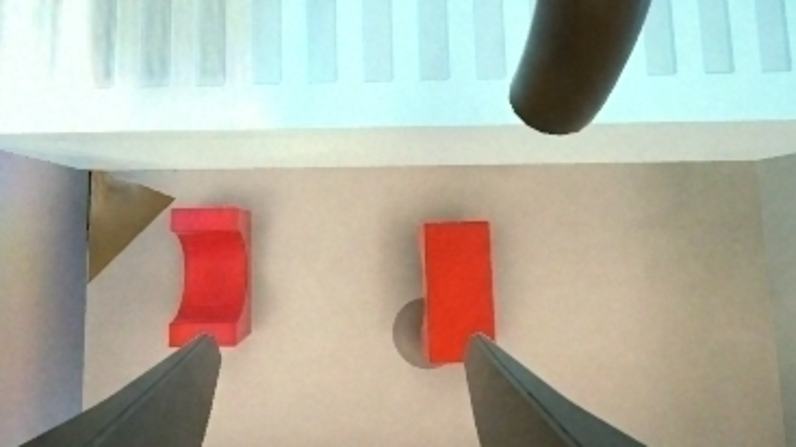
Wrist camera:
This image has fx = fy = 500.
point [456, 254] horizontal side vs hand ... right
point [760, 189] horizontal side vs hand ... right
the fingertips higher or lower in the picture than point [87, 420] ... higher
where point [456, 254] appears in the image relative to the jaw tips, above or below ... above
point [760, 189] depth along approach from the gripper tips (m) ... 0.118
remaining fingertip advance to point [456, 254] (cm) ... 7.8
